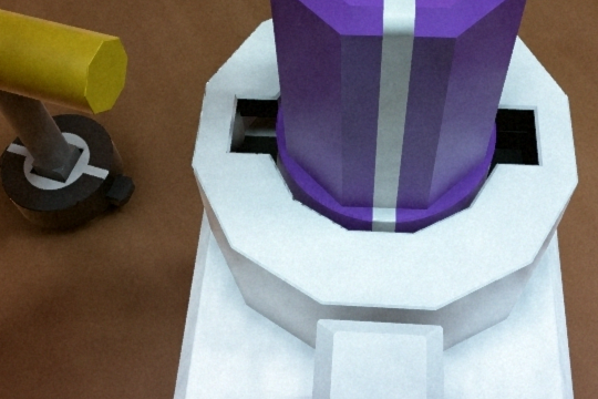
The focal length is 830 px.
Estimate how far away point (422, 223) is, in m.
0.111
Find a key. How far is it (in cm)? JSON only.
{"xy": [38, 61], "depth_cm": 17.1}
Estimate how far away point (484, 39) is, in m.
0.086
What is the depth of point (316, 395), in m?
0.088
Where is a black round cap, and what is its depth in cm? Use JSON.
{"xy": [86, 182], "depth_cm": 22.1}
